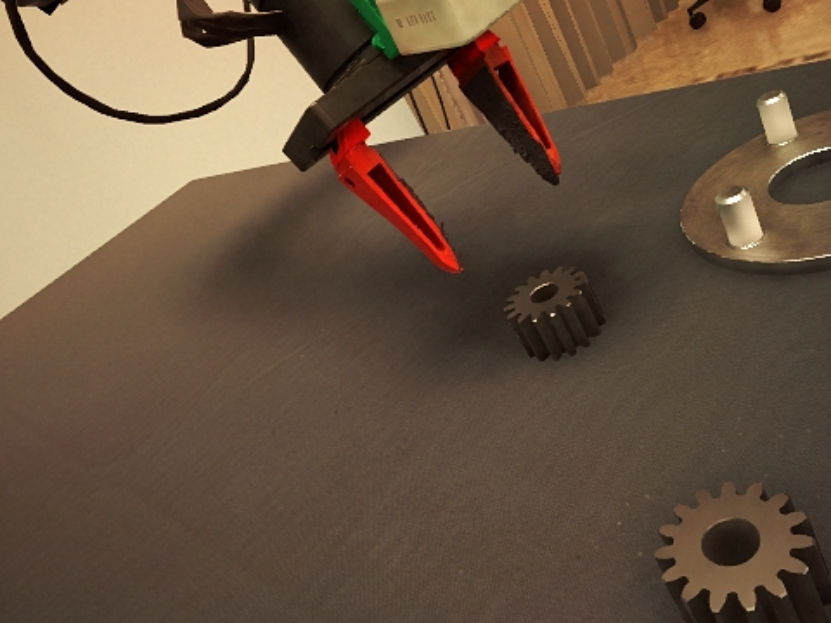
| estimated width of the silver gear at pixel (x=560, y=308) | 4.1 centimetres |
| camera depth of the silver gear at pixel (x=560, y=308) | 34.4 centimetres |
